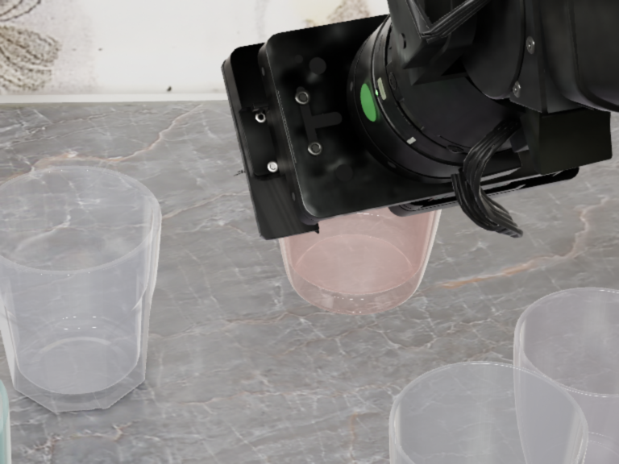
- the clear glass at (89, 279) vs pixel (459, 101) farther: The clear glass at (89, 279).
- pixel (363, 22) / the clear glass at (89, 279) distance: 231 mm.
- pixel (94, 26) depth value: 1144 mm.
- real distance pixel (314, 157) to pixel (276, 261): 349 mm.
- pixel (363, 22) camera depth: 668 mm.
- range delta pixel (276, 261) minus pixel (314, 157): 346 mm.
